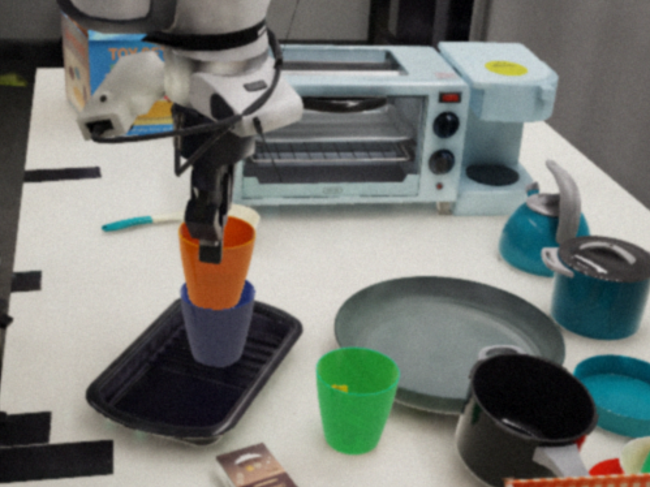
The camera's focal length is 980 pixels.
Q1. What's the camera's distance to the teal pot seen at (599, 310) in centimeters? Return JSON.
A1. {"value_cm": 111.0}

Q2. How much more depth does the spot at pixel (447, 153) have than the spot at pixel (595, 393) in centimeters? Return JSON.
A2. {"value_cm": 32.2}

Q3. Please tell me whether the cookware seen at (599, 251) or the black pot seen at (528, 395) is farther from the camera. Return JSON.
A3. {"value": "cookware"}

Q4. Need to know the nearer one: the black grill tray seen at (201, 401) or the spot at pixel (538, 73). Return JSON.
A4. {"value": "black grill tray seen at (201, 401)"}

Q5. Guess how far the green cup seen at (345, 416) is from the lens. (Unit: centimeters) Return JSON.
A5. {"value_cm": 89.1}

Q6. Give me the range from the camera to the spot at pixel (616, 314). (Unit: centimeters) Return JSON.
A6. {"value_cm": 111.1}

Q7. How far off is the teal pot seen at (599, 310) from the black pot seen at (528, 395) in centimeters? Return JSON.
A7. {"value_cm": 21.4}

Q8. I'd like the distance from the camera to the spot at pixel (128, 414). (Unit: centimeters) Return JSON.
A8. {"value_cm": 91.1}

